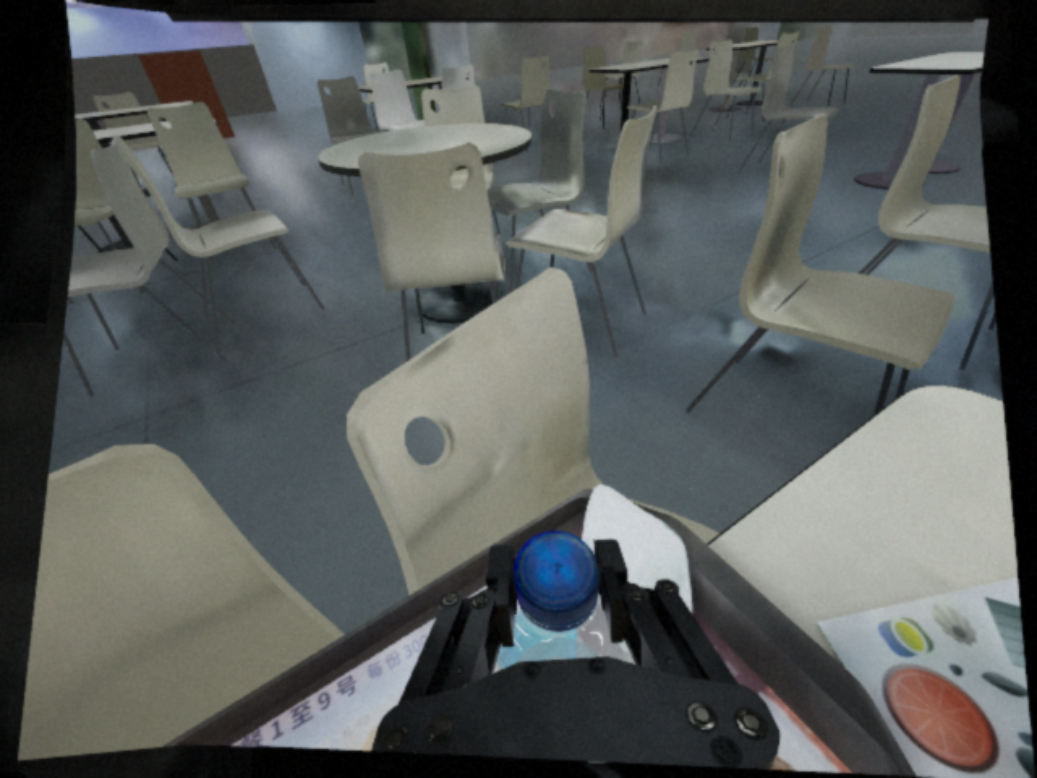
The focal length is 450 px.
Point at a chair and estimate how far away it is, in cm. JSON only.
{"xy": [888, 312], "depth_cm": 121.3}
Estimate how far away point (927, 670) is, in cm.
30.5
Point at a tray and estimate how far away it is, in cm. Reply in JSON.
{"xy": [838, 701], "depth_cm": 28.1}
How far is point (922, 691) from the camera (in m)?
0.30
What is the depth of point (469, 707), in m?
0.11
